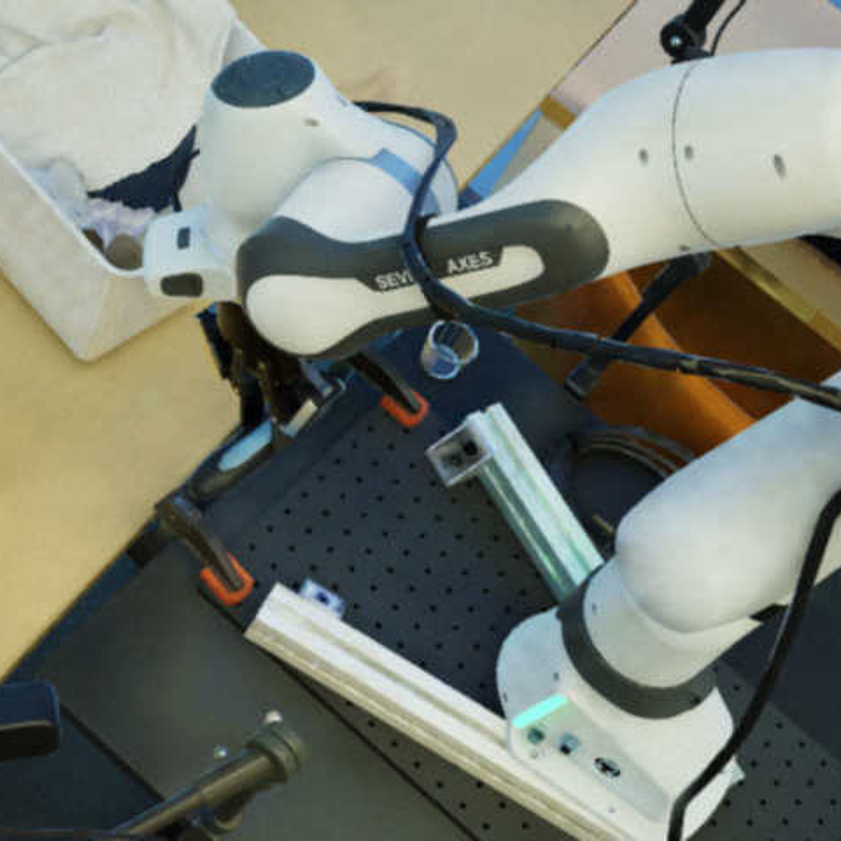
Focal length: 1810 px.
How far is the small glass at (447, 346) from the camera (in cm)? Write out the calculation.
Real size ≈ 5.8 cm
Edges: (425, 369), (467, 326)
Size in pixels = √((467 − 425)² + (369 − 326)²) = 60 px
Depth = focal length × real size / size in pixels = 1810 × 5.8 / 60 = 175.0 cm
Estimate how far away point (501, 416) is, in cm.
168.1
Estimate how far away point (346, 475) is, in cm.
164.2
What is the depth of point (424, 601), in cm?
160.1
